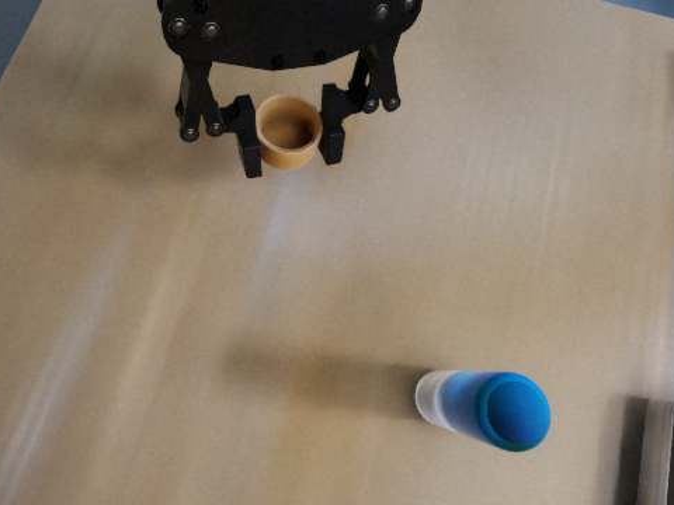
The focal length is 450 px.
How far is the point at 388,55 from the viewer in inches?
7.00

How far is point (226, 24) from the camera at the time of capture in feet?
0.474

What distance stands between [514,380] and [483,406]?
0.014 m

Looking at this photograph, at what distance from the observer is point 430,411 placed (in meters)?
0.208

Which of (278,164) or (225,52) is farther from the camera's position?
(278,164)

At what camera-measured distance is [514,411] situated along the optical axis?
0.510 feet

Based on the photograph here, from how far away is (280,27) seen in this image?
15.1 centimetres

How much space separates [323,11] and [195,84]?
51mm

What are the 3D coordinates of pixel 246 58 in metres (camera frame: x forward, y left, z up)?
(0.155, 0.032, 0.068)

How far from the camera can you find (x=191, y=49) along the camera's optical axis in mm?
146

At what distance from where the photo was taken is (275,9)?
0.146 meters

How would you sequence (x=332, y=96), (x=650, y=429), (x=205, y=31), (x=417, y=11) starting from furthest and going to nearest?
(x=650, y=429) > (x=332, y=96) > (x=417, y=11) > (x=205, y=31)

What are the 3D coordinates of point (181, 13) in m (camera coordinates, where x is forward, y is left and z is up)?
(0.137, 0.048, 0.075)

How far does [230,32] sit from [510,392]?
151 mm

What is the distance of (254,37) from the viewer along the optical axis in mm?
151

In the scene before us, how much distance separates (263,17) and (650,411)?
25.4 centimetres

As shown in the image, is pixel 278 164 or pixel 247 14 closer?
pixel 247 14
